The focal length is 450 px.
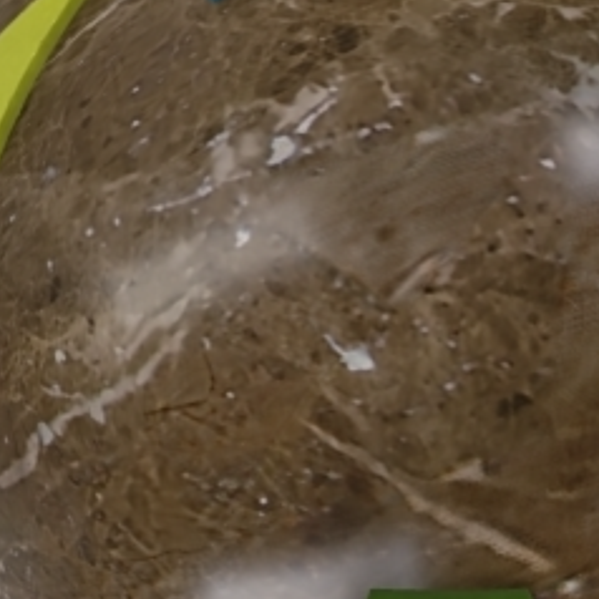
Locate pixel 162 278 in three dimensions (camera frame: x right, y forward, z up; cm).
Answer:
(-4.5, 14.1, 0.8)

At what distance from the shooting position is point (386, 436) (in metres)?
0.114

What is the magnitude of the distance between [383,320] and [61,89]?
180 millimetres

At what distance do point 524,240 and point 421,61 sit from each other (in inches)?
2.63

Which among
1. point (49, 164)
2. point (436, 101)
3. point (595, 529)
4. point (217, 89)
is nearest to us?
point (595, 529)

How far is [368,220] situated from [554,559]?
112mm

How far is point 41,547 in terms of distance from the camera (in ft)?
0.497

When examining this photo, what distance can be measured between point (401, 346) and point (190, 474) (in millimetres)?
77

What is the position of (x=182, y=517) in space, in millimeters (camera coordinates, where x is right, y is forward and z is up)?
(-42, 131, -67)

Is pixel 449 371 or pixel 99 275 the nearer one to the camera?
pixel 449 371

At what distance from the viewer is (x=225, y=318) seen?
0.434 feet

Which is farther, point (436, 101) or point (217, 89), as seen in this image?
point (217, 89)

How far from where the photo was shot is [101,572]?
5.52 inches

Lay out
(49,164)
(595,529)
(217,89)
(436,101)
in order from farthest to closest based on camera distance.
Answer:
(49,164), (217,89), (436,101), (595,529)

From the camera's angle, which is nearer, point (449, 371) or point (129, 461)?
point (449, 371)

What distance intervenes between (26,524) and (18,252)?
0.111 m

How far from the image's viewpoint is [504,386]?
0.349 ft

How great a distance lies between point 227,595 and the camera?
124mm

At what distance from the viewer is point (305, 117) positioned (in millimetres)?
133

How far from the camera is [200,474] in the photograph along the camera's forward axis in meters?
0.130

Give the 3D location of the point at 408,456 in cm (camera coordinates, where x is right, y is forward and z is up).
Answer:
(2.9, 11.2, -4.2)

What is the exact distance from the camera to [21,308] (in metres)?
0.163

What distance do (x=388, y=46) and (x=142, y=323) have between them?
117mm
